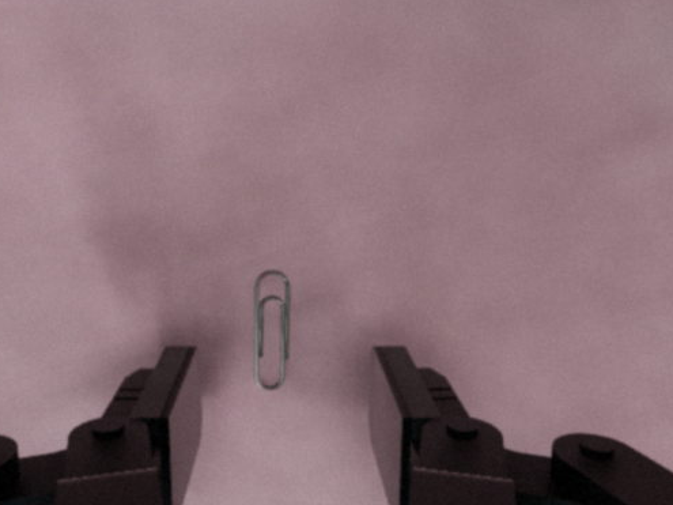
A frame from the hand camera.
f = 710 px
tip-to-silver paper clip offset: left by 0.0 cm; up by 1.5 cm; forward by 1.2 cm
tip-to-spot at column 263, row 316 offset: left by 0.5 cm; up by 1.4 cm; forward by 1.2 cm
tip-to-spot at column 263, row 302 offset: left by 0.5 cm; up by 1.7 cm; forward by 1.2 cm
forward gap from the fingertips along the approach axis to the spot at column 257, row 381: 1.2 cm
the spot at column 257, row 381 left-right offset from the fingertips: left by 0.6 cm
